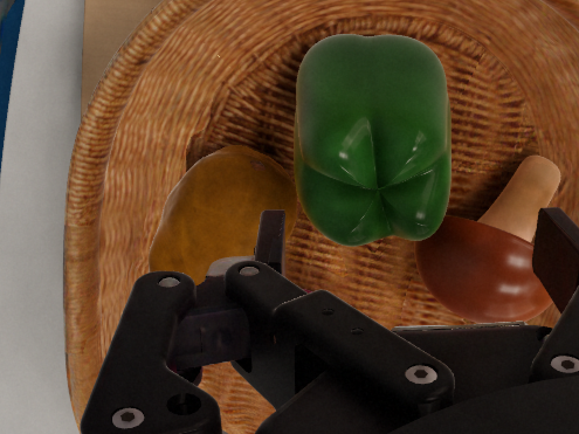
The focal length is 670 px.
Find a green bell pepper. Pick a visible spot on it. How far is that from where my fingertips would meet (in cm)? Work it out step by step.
Where the fingertips would meet: pixel (412, 227), depth ~ 21.0 cm
Green bell pepper: pixel (399, 179), depth ~ 23.6 cm
Forward = object depth - fingertip depth = 23.6 - 21.0 = 2.6 cm
Right of the fingertips ~ -0.2 cm
Down from the fingertips ~ -1.3 cm
Distance = sqrt(forward**2 + right**2 + down**2) = sqrt(2.6**2 + (-0.2)**2 + (-1.3)**2) = 2.9 cm
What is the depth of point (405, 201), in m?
0.239
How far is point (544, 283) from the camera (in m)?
0.191
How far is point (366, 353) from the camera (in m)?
0.115
